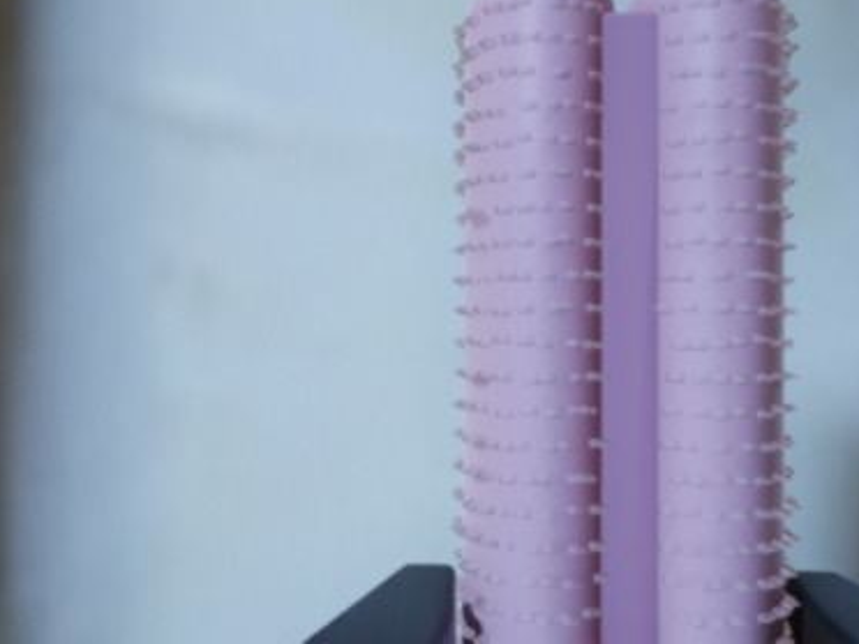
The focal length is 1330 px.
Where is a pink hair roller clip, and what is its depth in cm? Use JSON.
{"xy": [603, 165], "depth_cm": 9.5}
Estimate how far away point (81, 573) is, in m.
0.16
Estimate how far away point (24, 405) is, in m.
0.16
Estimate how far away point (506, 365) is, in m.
0.09
